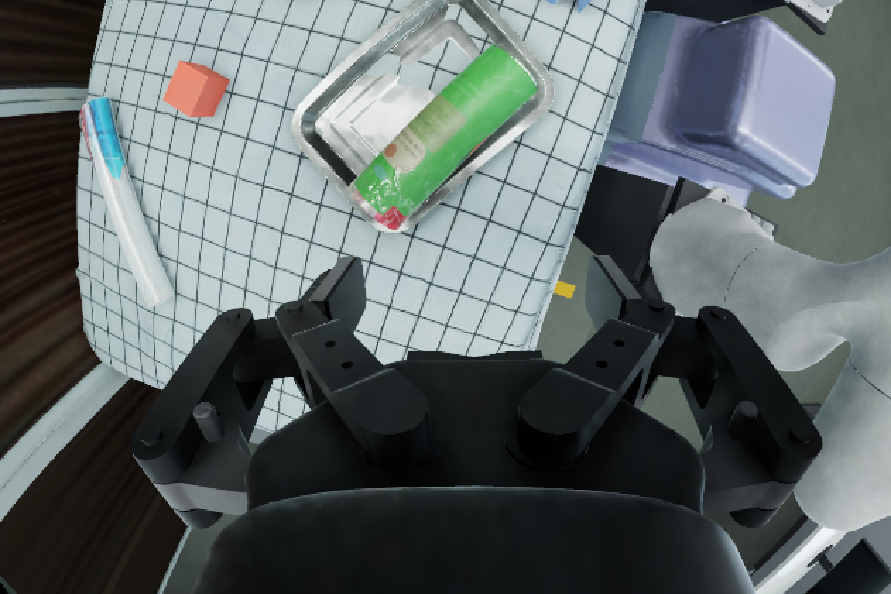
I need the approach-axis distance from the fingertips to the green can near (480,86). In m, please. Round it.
0.23
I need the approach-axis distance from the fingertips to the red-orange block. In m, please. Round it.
0.23
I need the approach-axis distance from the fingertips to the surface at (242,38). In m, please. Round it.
0.28
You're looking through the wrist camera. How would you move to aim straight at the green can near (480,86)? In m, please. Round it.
right: 0.00, up: 0.08
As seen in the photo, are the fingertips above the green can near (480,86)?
no
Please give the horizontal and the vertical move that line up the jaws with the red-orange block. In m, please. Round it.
left: 0.30, up: 0.10
